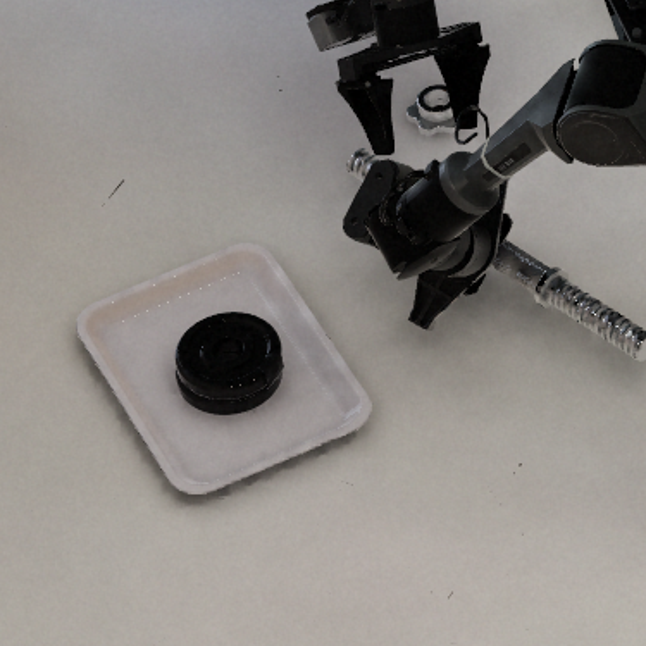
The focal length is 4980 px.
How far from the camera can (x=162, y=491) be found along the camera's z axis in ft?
14.268

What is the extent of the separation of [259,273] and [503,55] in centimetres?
35.3

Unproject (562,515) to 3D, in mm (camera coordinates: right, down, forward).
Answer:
(206, 166, 4278)

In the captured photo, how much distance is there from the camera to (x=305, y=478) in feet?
14.243

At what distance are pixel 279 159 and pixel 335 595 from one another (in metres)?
0.537

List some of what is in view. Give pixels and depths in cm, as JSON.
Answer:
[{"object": "dumbbell bar", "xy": [590, 310], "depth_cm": 436.2}, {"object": "black plate", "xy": [192, 364], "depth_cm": 440.0}, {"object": "white tray", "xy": [209, 447], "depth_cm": 437.5}]

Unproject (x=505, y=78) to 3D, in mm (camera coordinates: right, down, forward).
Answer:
(171, -229, 4658)

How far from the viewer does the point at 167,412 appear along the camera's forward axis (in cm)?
440.9

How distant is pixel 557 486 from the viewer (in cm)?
430.1

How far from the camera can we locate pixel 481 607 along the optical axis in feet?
13.838

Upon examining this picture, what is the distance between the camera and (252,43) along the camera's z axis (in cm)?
473.0

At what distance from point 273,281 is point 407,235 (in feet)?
1.022

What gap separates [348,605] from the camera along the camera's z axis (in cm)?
423.6

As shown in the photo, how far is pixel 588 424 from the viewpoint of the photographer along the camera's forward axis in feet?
14.261
